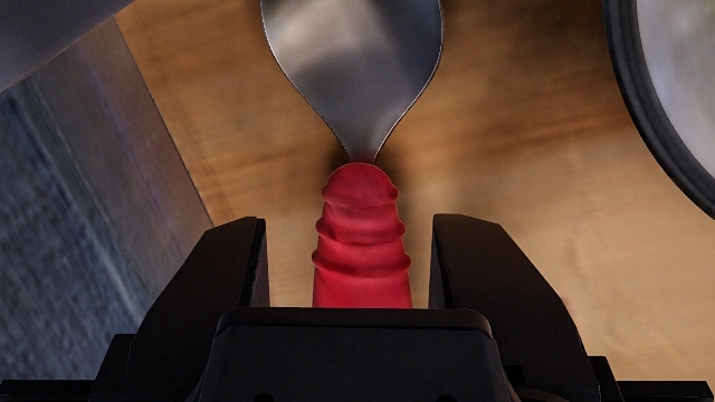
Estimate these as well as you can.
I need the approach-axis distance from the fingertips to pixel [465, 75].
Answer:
1.3 cm
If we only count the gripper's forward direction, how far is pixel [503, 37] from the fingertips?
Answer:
1.2 cm
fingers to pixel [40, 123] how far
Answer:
6.7 cm
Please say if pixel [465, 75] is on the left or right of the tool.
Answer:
right
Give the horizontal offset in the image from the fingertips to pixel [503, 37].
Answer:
right by 2.7 cm
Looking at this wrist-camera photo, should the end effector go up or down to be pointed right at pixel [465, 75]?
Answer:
up
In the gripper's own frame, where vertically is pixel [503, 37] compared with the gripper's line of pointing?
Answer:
up by 4.0 cm
